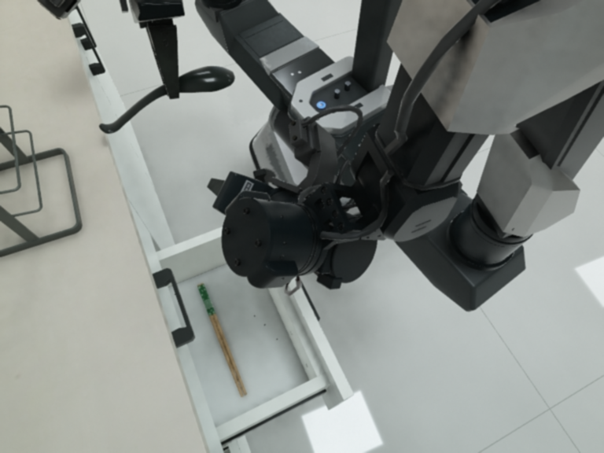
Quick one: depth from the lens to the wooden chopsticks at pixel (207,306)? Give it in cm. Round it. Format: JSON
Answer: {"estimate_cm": 78}
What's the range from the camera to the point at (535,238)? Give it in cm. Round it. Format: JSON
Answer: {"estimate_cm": 135}
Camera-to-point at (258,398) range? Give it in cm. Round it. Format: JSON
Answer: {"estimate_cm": 72}
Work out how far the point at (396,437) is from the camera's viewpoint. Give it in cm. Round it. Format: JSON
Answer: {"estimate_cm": 105}
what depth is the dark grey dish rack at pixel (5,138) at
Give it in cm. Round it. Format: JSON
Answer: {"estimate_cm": 41}
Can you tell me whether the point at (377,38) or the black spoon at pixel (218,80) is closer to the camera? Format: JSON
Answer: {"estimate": "black spoon at pixel (218,80)"}
